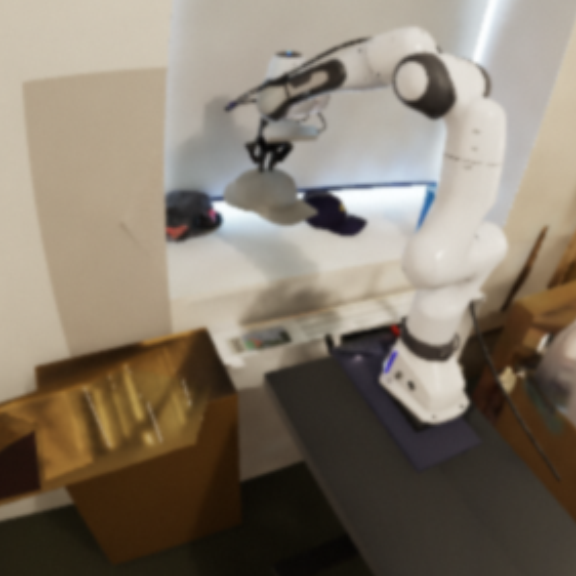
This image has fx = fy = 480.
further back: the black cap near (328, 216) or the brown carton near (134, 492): The black cap
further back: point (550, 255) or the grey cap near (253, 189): Point (550, 255)
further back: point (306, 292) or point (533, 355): Point (533, 355)
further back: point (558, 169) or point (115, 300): Point (558, 169)
